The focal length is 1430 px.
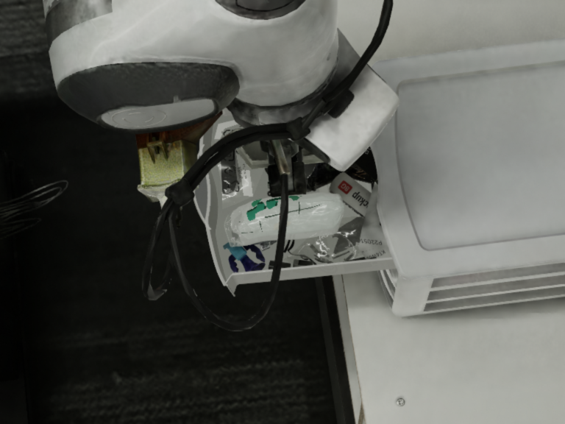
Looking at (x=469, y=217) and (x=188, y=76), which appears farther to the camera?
(x=469, y=217)

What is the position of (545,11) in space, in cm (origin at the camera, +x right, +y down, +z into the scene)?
(24.4, -18.6, 133.2)

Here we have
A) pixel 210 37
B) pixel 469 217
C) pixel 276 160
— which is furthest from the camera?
pixel 469 217

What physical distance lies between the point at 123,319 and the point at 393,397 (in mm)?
942

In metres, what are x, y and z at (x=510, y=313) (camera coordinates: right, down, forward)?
(0.201, 0.089, 1.267)

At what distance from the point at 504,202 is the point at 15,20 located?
4.314ft

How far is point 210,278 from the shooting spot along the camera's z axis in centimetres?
214.5

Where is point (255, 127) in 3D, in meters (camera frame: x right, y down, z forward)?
(-0.017, -0.054, 0.915)

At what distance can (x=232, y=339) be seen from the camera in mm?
2122

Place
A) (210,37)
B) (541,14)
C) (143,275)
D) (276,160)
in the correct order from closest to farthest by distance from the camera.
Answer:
(210,37) → (143,275) → (276,160) → (541,14)

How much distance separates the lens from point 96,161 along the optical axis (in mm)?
2194

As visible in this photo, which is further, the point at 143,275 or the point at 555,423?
the point at 555,423

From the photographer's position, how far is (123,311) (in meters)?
2.14

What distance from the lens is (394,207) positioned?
1115 millimetres

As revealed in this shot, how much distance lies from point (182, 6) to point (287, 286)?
1.34 meters

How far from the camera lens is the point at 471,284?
115.7 centimetres

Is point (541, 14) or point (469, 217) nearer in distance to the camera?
point (469, 217)

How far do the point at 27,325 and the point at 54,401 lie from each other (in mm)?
121

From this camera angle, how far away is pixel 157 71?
83.9 centimetres

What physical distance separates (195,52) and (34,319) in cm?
136.6

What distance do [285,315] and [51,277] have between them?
0.36 m

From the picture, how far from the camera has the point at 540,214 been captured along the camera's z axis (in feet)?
3.65

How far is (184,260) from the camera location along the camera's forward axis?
2153 mm
